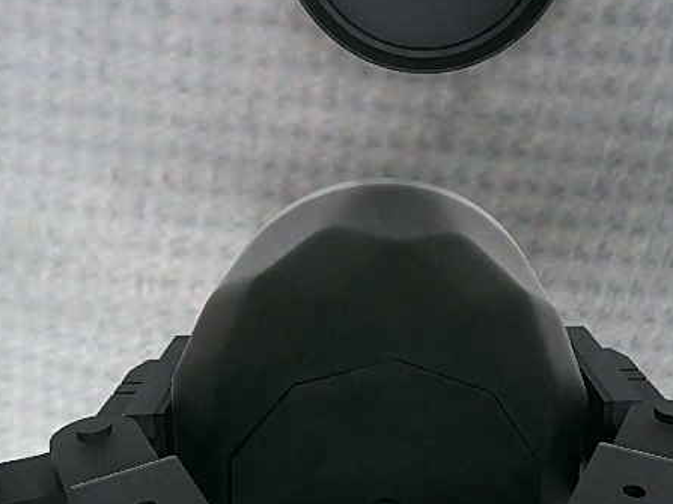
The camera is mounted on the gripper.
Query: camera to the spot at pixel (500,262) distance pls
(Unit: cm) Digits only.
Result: 12.1
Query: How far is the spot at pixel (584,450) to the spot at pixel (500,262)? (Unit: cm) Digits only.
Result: 3.7
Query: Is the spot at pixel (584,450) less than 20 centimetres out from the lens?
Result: yes
